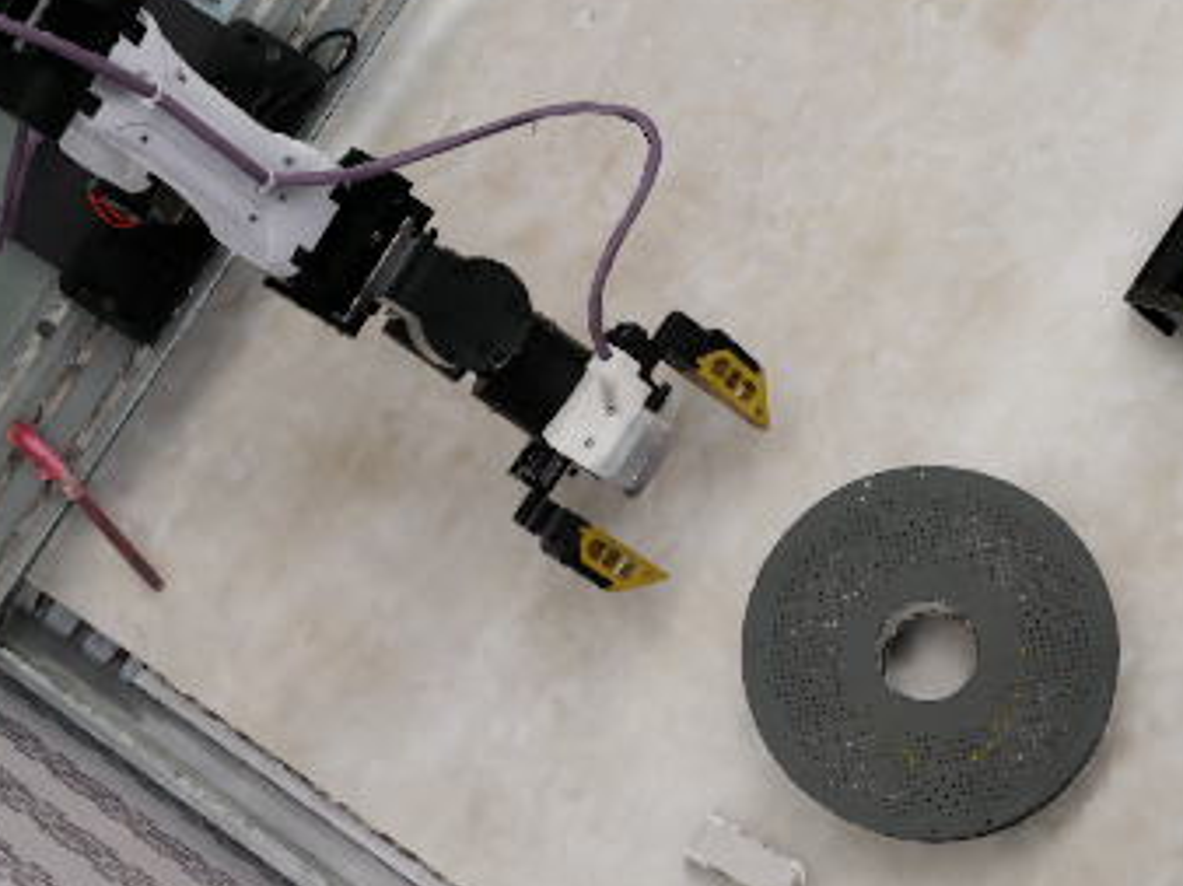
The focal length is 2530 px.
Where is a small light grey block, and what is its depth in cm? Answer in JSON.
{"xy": [736, 859], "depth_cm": 138.3}
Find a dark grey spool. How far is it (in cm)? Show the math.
Position in the image: (950, 814)
Edge pixels: (931, 465), (931, 843)
Span in pixels = 843 - 465 = 378 px
Physical span: about 21.0 cm
Distance = focal length * physical span / span in pixels = 2530 * 21.0 / 378 = 140.6 cm
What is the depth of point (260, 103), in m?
1.51
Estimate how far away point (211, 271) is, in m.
1.52
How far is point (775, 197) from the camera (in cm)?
146.3
